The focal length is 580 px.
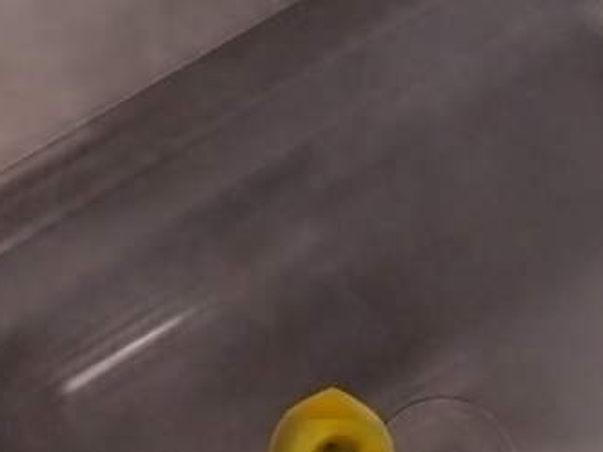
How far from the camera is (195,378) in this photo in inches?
5.92

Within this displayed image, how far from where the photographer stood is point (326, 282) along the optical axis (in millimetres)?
148

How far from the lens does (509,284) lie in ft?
0.477

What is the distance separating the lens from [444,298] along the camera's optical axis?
0.146m

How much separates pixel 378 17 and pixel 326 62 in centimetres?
1.2

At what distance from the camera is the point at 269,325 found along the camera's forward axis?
0.489 ft

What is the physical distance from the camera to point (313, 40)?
0.333ft

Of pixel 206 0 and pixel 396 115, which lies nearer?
pixel 206 0

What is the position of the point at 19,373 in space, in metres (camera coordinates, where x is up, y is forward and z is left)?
(-0.036, 0.153, 0.070)

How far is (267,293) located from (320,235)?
0.065 ft

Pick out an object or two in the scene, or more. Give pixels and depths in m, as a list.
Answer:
- knife (322, 440): 0.097 m

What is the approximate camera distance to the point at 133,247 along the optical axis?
0.144 metres

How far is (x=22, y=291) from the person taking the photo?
13.3 centimetres

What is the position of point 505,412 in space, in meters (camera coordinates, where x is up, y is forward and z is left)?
(-0.047, 0.146, -0.051)

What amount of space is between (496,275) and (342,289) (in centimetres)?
3.9

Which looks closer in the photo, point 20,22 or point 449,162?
point 20,22

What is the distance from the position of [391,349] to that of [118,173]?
3.16 inches

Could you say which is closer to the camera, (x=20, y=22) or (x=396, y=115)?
(x=20, y=22)
